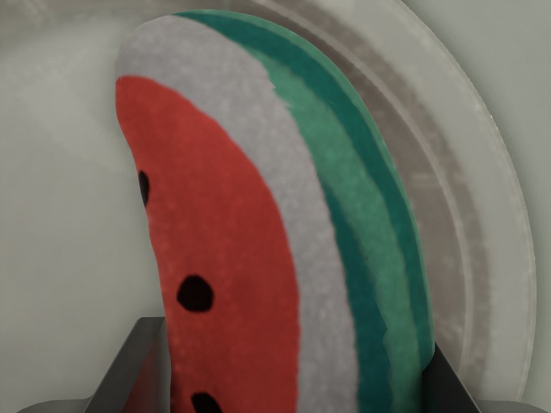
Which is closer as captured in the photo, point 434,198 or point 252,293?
point 252,293

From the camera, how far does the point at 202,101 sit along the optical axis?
0.083 meters

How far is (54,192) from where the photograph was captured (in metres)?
0.129

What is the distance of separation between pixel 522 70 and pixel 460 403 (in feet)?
0.262

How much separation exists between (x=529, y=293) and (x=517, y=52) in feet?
0.179

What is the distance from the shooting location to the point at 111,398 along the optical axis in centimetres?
8.1

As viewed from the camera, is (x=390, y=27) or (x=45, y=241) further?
(x=45, y=241)

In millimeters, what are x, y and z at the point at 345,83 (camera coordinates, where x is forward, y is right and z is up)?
(92, 12, 21)

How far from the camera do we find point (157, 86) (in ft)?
0.280

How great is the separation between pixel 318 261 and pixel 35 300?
0.284ft

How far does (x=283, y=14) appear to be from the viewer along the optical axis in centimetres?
10.7

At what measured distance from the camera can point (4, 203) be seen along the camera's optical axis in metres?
0.130

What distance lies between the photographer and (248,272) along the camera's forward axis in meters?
0.084

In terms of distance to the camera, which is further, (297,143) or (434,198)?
(434,198)

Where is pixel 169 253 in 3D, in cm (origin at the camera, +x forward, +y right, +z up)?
(9.2, -1.8, -0.8)

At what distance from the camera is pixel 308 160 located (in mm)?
83

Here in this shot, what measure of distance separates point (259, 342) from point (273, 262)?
0.013 m
